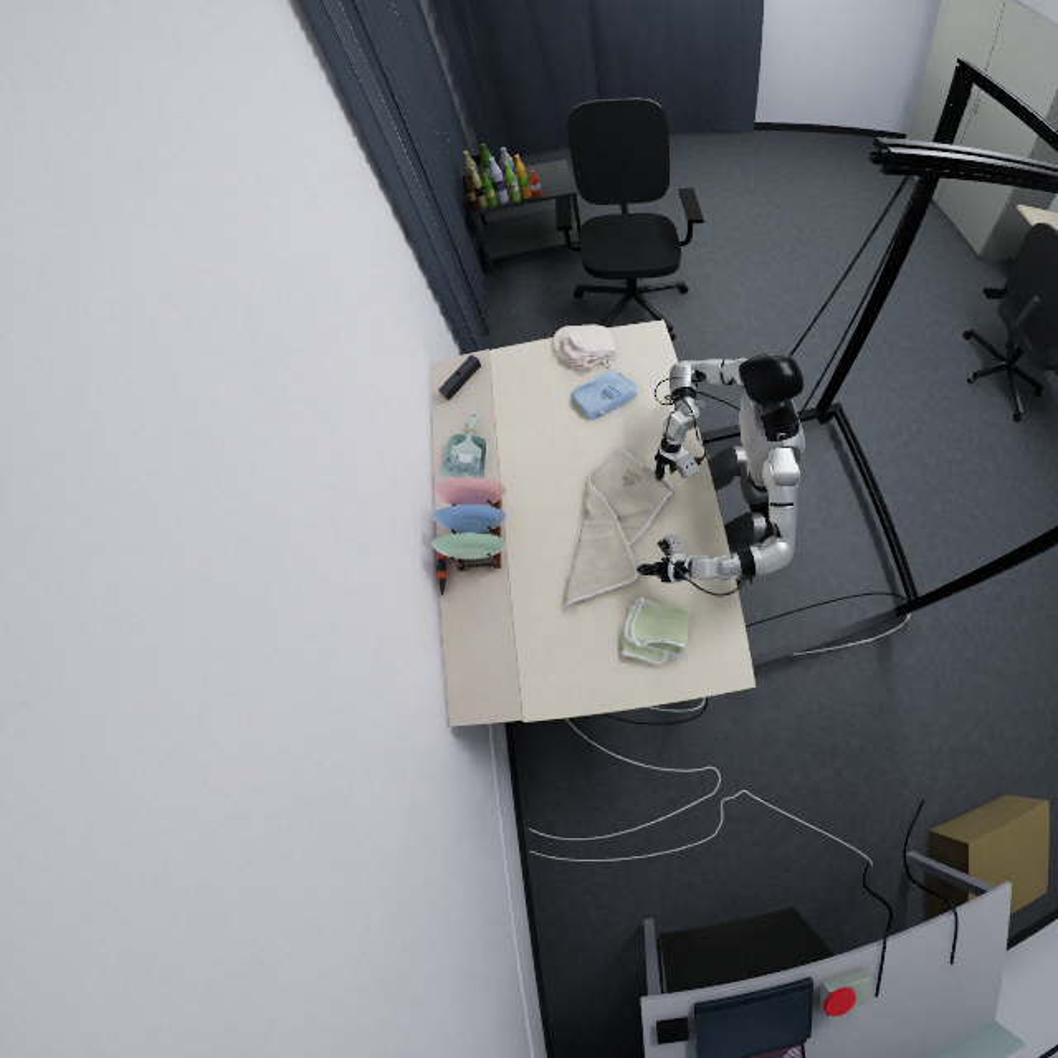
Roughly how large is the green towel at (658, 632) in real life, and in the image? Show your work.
Real size ≈ 16.9 cm
Endpoints: (623, 625), (687, 639)
Size in the image = sqrt((687 - 623)^2 + (639 - 625)^2) = 66 px
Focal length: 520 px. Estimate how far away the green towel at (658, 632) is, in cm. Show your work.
Depth = focal length * real size / size in the image = 520 * 16.9 / 66 = 133.2 cm
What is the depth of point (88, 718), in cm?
33.9
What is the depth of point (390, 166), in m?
1.35
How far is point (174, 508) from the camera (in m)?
0.52
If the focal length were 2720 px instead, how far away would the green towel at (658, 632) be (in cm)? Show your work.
Depth = focal length * real size / size in the image = 2720 * 16.9 / 66 = 696.5 cm
